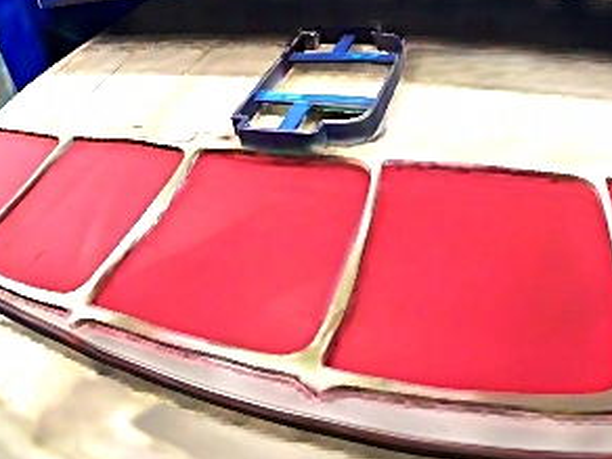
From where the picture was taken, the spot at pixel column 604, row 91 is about 47.2 centimetres away.
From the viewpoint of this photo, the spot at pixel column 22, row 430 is 34.1 centimetres away.
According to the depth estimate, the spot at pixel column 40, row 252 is 45.5 centimetres from the camera.
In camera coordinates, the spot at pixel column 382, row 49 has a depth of 60.5 centimetres.
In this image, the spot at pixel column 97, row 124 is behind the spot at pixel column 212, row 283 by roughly 20.4 centimetres.
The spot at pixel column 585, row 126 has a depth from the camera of 43.4 centimetres.
